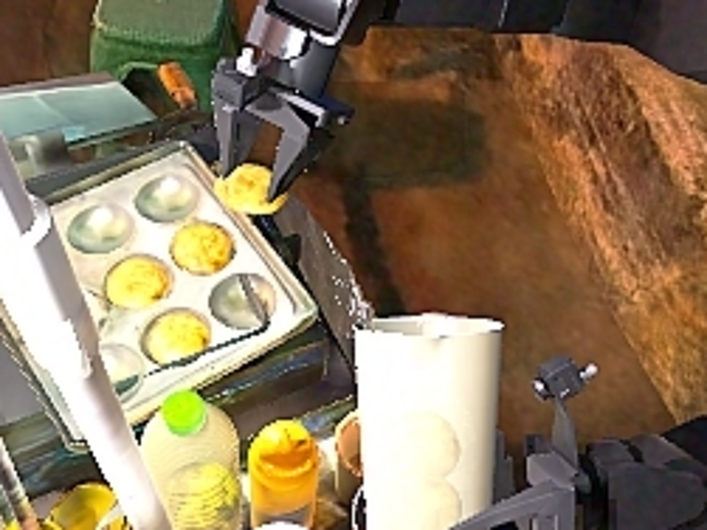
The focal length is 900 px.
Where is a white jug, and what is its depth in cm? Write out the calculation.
Position in the image: (426, 384)
Endpoints: (360, 448), (495, 448)
Span in pixels = 495 - 360 = 135 px
Physical span ≈ 9.4 cm
Distance = focal length · physical span / span in pixels = 900 · 9.4 / 135 = 62.7 cm
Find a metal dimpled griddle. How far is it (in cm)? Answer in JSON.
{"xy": [145, 195], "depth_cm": 90.6}
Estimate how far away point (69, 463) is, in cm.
81.9
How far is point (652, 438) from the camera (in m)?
0.70
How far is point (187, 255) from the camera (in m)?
0.86
